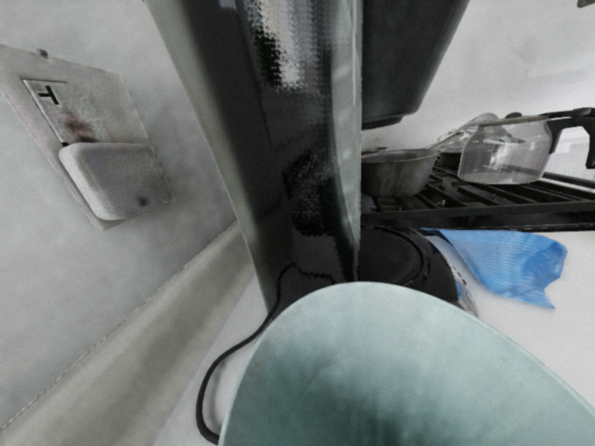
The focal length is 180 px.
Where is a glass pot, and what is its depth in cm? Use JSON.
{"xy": [512, 136], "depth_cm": 37.9}
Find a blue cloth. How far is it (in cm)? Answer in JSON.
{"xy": [516, 262], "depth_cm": 25.0}
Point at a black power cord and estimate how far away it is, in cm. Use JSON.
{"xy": [207, 433], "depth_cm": 14.6}
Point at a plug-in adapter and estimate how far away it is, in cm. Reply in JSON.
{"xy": [109, 167], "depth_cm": 13.3}
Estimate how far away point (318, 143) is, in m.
0.119
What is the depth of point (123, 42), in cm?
17.7
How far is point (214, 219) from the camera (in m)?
0.292
